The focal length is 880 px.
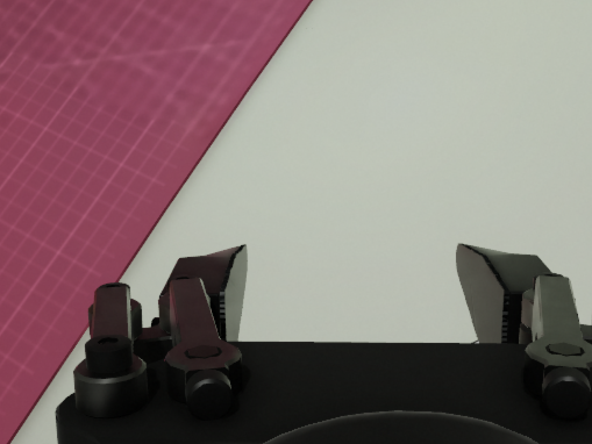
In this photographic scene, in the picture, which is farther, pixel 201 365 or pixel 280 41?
pixel 280 41

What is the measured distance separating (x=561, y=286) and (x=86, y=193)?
299 mm

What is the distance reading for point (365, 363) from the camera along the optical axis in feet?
0.453

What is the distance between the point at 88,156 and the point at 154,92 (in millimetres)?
45

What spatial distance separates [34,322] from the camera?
388 millimetres

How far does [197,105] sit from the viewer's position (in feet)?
1.384

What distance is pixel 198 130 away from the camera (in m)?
0.415

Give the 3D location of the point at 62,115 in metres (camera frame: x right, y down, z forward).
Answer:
(-0.116, -0.053, 0.439)

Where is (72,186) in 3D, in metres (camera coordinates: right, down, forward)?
(-0.106, -0.017, 0.417)

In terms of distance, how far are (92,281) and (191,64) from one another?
0.119m

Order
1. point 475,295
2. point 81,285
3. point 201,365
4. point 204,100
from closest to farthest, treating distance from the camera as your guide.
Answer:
point 201,365, point 475,295, point 81,285, point 204,100

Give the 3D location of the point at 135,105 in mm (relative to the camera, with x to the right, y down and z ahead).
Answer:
(-78, -57, 431)

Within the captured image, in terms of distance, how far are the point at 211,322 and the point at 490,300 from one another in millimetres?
76

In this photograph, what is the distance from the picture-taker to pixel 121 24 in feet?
1.501

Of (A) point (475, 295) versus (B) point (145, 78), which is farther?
(B) point (145, 78)

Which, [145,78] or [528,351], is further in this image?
[145,78]

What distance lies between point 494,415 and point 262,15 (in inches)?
13.59

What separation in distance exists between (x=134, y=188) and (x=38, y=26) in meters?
0.125

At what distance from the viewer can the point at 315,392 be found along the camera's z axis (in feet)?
0.419

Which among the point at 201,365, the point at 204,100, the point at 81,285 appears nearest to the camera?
the point at 201,365

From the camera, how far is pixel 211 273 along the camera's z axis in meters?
0.190

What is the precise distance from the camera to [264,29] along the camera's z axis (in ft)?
1.422

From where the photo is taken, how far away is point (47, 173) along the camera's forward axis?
0.424 m
